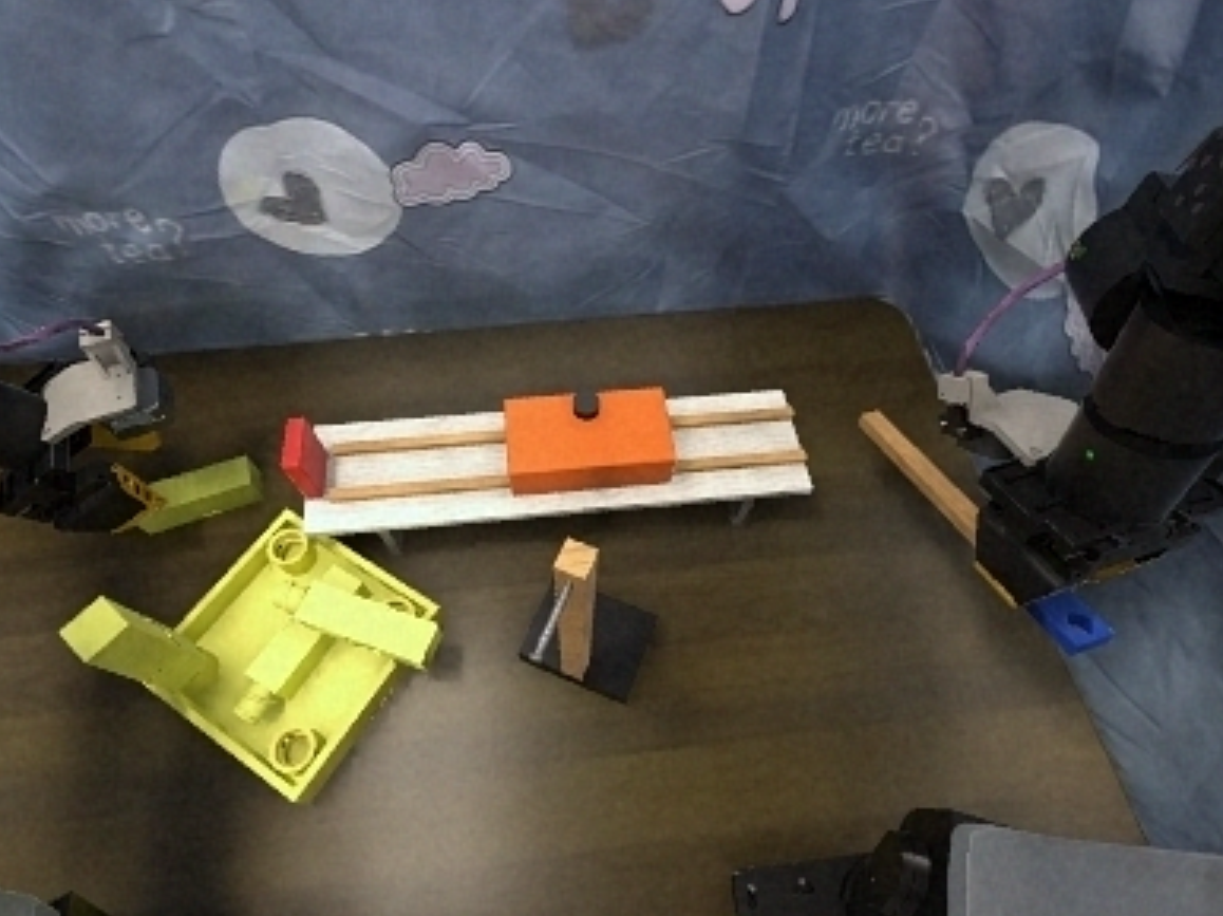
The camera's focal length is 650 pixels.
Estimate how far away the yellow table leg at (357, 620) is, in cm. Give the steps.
True span ≈ 12.7 cm
Opposite edges: (275, 591), (436, 649)
Apparent span = √((436 − 275)² + (649 − 591)²) = 171 px
Distance from the camera = focal length × true span / apparent span = 650 × 12.7 / 171 = 48.3 cm
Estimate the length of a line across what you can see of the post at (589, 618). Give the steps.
True span ≈ 9.1 cm
Opposite edges: (541, 599), (649, 642)
Apparent span = √((649 − 541)² + (642 − 599)²) = 116 px
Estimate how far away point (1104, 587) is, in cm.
48.4
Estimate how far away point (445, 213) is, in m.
0.536
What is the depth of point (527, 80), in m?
0.444
